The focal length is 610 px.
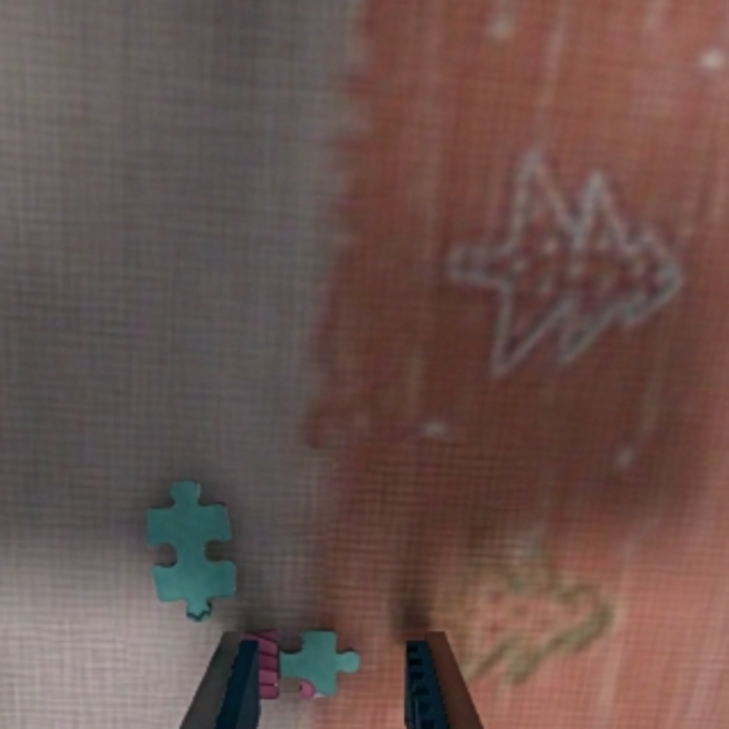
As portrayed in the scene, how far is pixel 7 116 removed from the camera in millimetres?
104

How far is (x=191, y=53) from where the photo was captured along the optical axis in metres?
0.106

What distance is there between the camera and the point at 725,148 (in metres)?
0.116

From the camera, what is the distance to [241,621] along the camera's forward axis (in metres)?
0.120

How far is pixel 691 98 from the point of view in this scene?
0.376 ft

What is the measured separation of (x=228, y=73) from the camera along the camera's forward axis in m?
0.107

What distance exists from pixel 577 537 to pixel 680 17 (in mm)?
96

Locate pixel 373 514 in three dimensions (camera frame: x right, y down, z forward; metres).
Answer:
(0.002, 0.031, 0.119)

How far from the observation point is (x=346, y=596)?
0.121 metres

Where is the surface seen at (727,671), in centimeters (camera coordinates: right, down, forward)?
(8.0, 6.9, 13.2)

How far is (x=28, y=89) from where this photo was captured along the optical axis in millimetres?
104

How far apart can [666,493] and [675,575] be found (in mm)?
19

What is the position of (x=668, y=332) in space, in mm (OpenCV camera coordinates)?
(58, -5, 120)

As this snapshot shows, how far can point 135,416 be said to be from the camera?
11.3 centimetres

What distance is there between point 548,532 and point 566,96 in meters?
0.081
